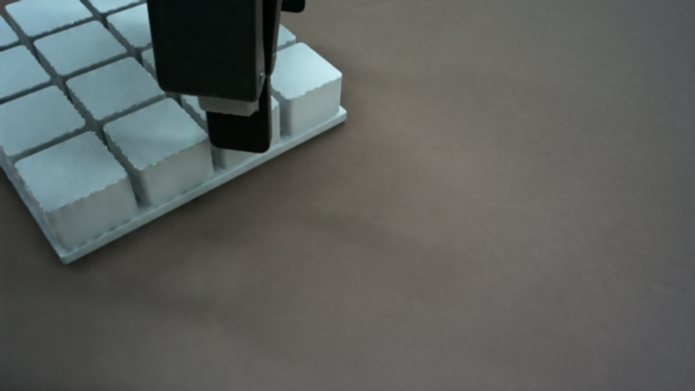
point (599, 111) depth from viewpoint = 28.7 centimeters
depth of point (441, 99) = 28.5 centimeters
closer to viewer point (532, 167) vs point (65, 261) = point (65, 261)
